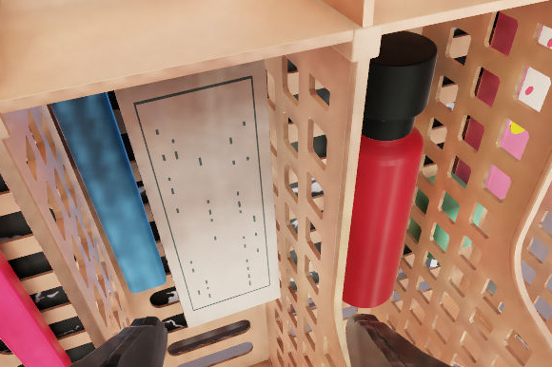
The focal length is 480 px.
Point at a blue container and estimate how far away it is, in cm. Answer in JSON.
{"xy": [114, 196], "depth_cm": 18.4}
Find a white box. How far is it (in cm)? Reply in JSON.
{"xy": [170, 125], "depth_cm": 14.3}
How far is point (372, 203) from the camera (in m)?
0.225
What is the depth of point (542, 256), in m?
0.362
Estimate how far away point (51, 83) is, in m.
0.092
